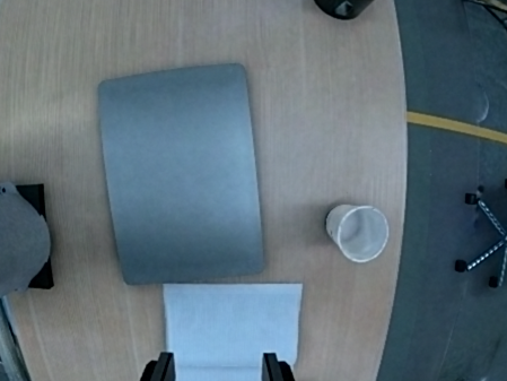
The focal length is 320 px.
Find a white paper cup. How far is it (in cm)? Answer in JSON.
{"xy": [363, 222], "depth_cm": 43.9}
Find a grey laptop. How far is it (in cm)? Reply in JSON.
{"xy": [171, 158], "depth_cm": 41.9}
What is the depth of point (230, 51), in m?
0.398
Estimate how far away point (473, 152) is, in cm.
110.3
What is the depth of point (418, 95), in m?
1.051
